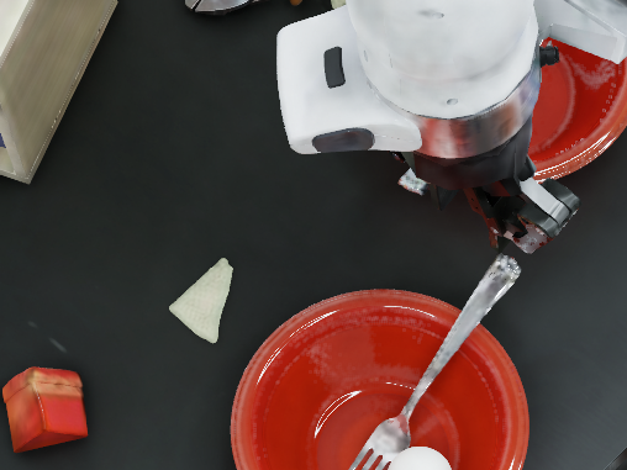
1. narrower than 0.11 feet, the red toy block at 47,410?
no
